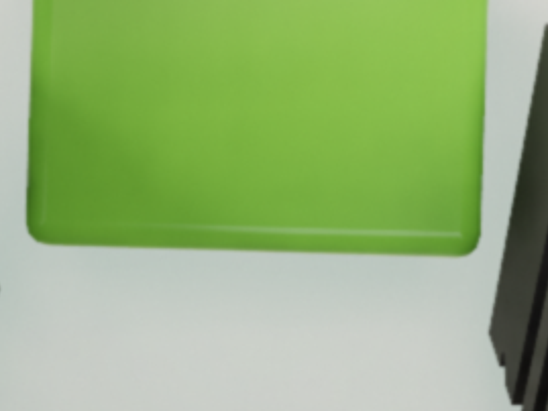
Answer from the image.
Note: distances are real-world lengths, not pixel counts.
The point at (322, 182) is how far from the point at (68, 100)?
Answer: 1.7cm
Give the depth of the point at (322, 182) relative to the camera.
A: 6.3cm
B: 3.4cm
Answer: A: 6.3cm
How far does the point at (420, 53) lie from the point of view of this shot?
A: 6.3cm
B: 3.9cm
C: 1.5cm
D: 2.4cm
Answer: A: 6.3cm
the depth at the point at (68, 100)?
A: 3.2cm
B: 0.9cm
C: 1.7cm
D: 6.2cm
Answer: D: 6.2cm
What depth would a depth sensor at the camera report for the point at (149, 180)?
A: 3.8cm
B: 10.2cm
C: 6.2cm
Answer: C: 6.2cm
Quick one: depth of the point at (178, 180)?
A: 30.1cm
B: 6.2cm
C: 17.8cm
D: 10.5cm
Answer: B: 6.2cm
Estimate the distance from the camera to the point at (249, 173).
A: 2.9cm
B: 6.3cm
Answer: B: 6.3cm
